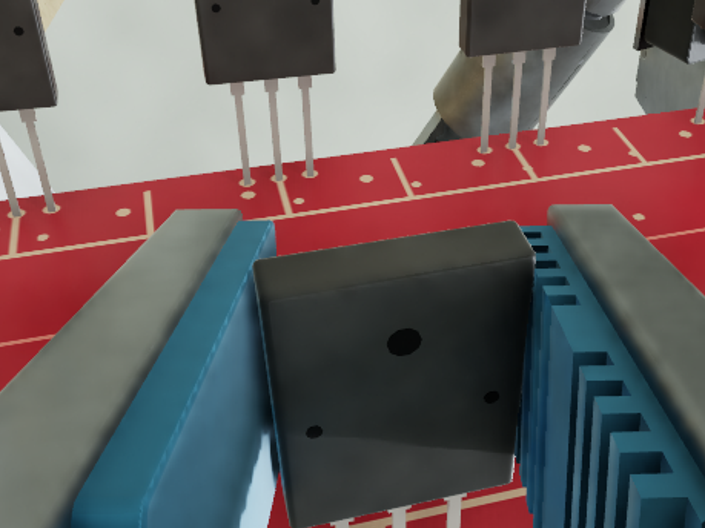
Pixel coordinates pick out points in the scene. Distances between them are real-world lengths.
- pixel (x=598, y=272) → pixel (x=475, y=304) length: 1 cm
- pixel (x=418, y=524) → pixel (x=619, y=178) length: 8 cm
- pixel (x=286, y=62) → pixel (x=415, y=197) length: 3 cm
